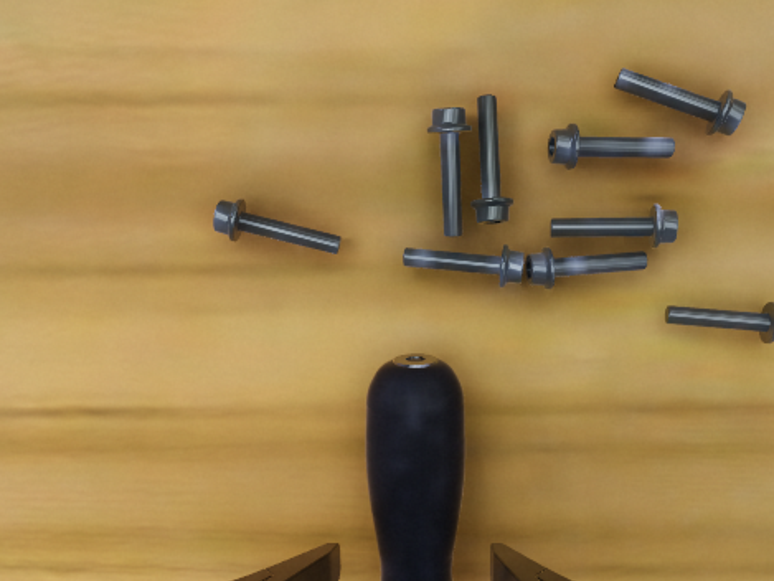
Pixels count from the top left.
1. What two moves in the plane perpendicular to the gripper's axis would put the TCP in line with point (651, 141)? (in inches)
2.8 inches right and 5.0 inches up
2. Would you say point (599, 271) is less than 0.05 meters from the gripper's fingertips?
no
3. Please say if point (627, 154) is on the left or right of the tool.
right
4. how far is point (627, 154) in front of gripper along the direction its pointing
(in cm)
0.7 centimeters
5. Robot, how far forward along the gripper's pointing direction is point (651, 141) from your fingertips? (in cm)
0.7 centimeters
